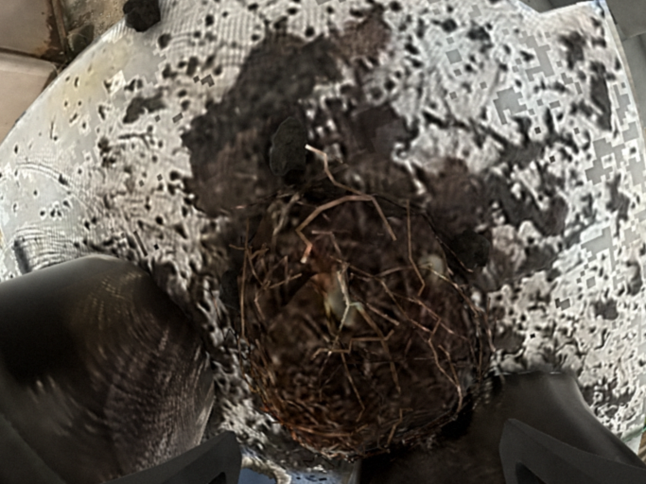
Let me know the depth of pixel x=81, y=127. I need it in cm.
17.9 cm

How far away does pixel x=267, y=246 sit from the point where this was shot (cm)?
15.2 cm

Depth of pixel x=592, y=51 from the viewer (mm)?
129 mm

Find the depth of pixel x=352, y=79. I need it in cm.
15.4 cm

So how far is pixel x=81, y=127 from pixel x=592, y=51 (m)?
0.295 m

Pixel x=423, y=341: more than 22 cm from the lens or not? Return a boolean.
false

